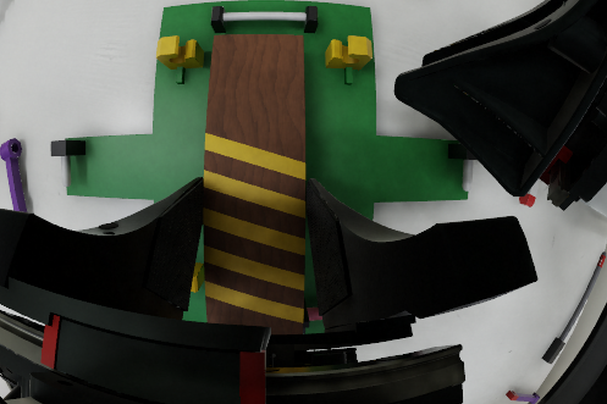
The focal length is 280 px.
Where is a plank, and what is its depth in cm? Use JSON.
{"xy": [249, 134], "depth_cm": 14.5}
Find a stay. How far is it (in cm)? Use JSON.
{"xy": [7, 151], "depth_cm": 16.9}
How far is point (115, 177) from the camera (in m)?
0.18
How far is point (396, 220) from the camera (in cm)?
20.0
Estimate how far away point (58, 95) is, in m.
0.19
